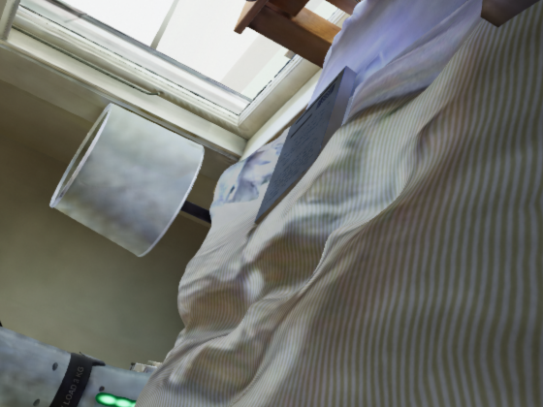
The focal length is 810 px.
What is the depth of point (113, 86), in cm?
181.3
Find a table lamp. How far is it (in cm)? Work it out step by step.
Position in the image: (113, 167)
Endpoints: (113, 241), (174, 132)
Span in pixels = sqrt((174 - 113)^2 + (241 - 132)^2) = 125 px
True span ≈ 26.4 cm
Depth = focal length * true span / span in pixels = 810 * 26.4 / 125 = 171.1 cm
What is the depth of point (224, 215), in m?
1.098
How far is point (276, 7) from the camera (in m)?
1.308
